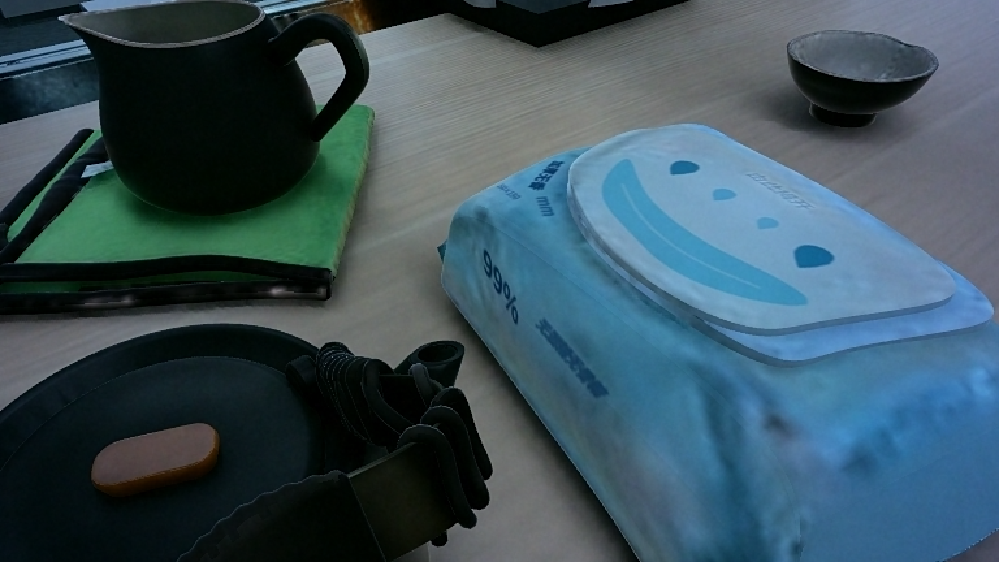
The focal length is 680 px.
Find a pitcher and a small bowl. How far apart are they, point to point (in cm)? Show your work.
Pitcher: pixel (172, 65), depth: about 25.5 cm
Small bowl: pixel (824, 72), depth: about 34.3 cm
Difference across the image: about 28.6 cm
Depth difference = 34.3 - 25.5 = 8.8 cm
Total distance = sqrt(difference across the image^2 + depth difference^2) = sqrt(28.6^2 + 8.8^2) = 29.9 cm
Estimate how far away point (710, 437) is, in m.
0.150
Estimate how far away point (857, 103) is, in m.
0.346
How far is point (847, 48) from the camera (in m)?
0.390
